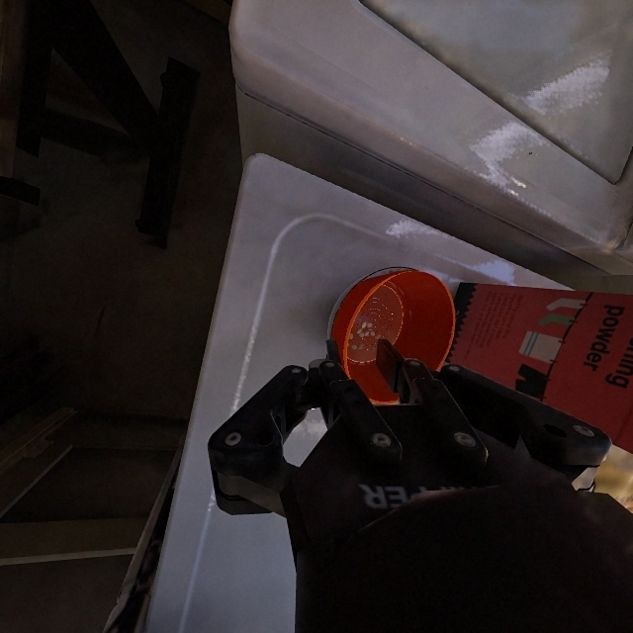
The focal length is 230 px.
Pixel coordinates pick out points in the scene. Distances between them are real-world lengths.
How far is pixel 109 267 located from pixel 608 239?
1.41 metres

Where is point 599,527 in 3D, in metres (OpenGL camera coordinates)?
(0.039, -0.029, -0.031)

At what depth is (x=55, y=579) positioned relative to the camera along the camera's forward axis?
526 mm

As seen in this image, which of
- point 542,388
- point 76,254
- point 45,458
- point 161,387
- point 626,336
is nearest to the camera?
point 626,336

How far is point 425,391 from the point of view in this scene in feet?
0.30

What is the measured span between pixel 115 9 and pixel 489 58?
4.367ft

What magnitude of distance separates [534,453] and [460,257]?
244 millimetres

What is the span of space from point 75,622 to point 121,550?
126 mm

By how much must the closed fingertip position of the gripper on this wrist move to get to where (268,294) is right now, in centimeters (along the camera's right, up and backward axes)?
(-7.7, 4.8, -5.3)

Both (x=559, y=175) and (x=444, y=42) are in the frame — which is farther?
(x=559, y=175)

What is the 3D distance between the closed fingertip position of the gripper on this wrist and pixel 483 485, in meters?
0.11

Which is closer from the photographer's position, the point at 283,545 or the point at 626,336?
the point at 626,336

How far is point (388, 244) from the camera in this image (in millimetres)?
245

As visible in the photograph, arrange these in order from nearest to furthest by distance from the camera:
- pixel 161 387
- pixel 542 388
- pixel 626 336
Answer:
pixel 626 336 → pixel 542 388 → pixel 161 387

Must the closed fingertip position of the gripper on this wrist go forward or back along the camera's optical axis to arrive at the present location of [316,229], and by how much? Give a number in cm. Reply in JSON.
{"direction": "forward", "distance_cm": 5.4}

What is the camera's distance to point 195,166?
37.36 inches

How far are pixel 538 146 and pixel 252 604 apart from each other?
0.68 meters

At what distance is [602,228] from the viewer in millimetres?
329

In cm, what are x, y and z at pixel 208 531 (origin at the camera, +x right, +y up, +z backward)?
(-12.1, -24.1, -25.6)

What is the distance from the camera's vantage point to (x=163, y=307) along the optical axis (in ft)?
3.32

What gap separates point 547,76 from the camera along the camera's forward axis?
0.26 metres

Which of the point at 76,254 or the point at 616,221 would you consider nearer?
the point at 616,221

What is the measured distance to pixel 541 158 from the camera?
0.925 feet

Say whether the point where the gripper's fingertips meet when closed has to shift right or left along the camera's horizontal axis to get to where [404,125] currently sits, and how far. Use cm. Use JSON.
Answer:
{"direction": "right", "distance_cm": 5.8}

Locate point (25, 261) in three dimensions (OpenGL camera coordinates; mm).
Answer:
(-1099, 207, -860)

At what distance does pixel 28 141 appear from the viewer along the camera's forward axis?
1.117ft

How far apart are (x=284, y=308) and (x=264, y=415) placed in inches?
6.05
